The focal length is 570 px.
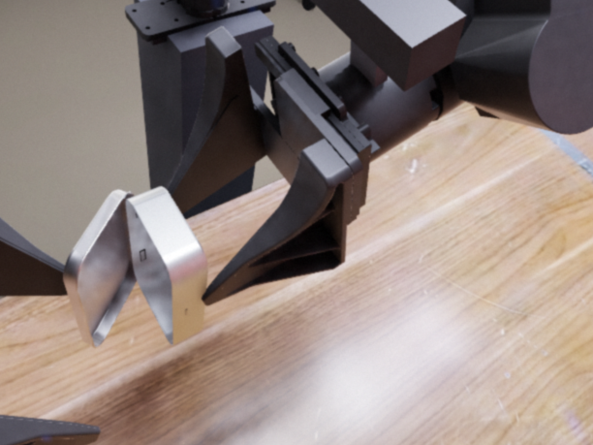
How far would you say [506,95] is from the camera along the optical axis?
0.789 feet

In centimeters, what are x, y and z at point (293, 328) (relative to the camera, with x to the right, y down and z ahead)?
(-0.4, 8.9, 49.5)

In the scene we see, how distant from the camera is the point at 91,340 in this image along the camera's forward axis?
31.7cm

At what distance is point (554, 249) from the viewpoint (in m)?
0.59

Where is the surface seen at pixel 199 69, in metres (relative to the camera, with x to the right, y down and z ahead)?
(-0.129, -0.202, 0.724)

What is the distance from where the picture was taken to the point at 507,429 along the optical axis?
47.5cm

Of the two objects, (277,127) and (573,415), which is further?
(573,415)

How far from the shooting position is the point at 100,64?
188.9 cm

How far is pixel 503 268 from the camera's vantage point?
0.56 metres

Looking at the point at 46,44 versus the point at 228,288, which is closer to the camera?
the point at 228,288

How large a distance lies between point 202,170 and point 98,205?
4.414 ft

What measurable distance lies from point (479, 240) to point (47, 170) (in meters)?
1.38

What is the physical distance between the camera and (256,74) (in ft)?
2.62

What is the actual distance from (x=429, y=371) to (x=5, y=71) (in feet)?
5.95

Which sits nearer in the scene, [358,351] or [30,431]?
[30,431]

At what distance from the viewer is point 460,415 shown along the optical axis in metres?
0.47

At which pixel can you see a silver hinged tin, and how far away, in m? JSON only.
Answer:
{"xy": [121, 233], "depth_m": 0.327}

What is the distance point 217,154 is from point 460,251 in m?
0.33
